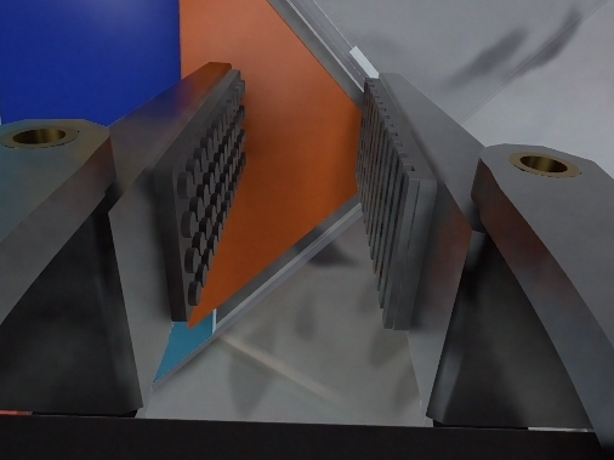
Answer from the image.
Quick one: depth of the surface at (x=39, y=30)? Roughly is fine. 11 cm
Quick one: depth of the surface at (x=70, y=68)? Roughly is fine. 11 cm
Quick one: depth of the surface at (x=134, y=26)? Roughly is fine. 11 cm
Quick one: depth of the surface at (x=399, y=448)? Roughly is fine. 2 cm
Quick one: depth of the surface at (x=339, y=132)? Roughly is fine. 11 cm
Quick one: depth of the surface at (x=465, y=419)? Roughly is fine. 5 cm
